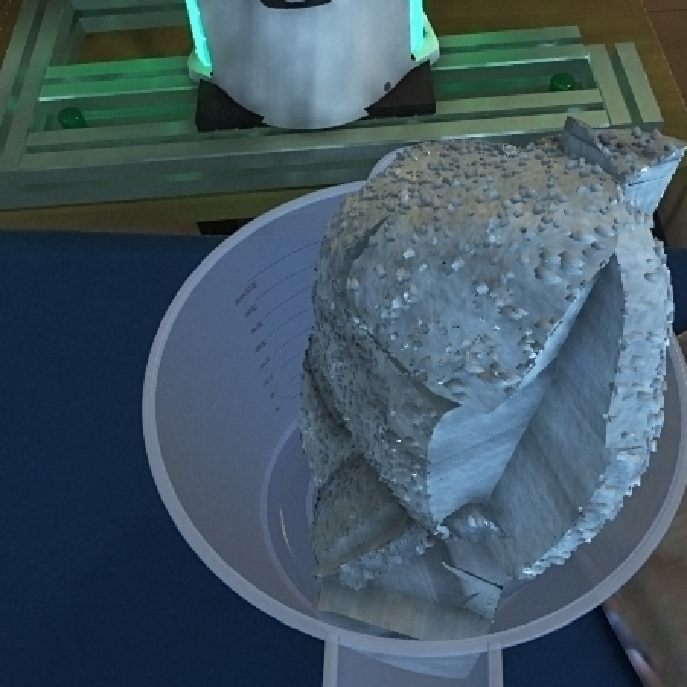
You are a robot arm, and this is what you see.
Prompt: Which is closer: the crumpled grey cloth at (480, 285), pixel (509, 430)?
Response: crumpled grey cloth at (480, 285)

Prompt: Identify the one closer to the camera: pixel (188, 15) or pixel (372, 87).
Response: pixel (372, 87)

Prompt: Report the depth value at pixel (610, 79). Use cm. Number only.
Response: 47.8

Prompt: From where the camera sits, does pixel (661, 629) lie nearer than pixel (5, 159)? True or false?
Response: True.

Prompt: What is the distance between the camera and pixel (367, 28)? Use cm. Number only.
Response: 43.3

